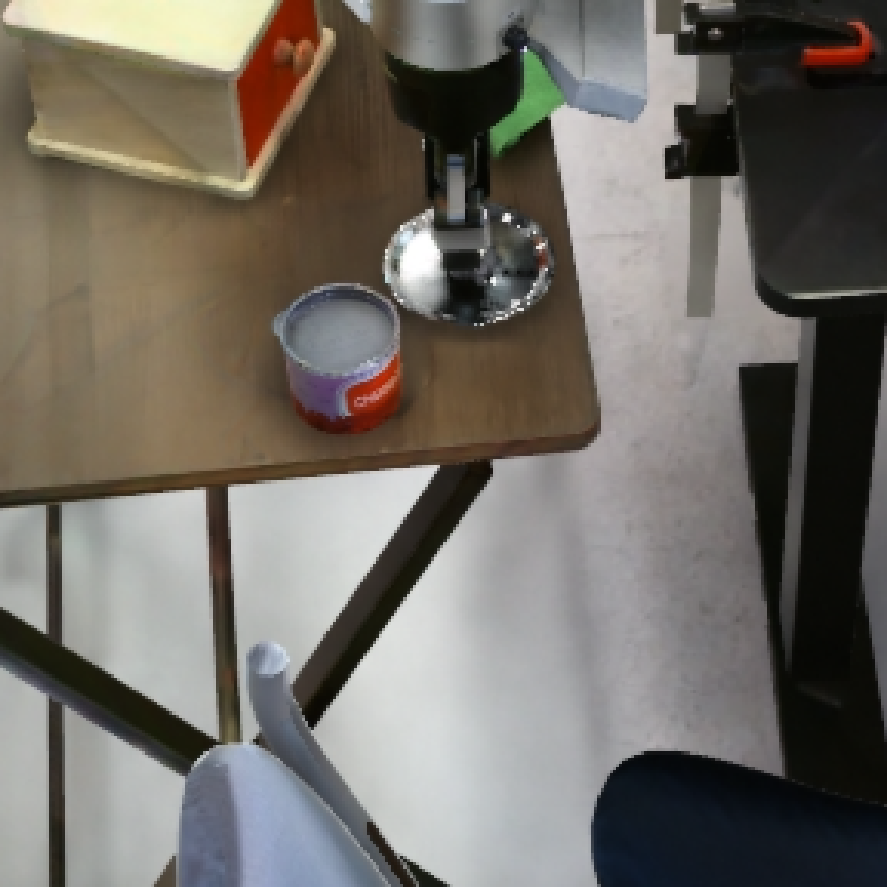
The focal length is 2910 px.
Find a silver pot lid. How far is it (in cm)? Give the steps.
Pixel: (509, 294)
Endpoints: (384, 264), (554, 264)
Span in the image = 554 − 384 = 170 px
Actual span ≈ 9.7 cm
Depth = focal length × actual span / span in the image = 2910 × 9.7 / 170 = 166.0 cm
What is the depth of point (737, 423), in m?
2.512
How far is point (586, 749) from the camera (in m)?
2.311
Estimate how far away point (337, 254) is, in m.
1.712
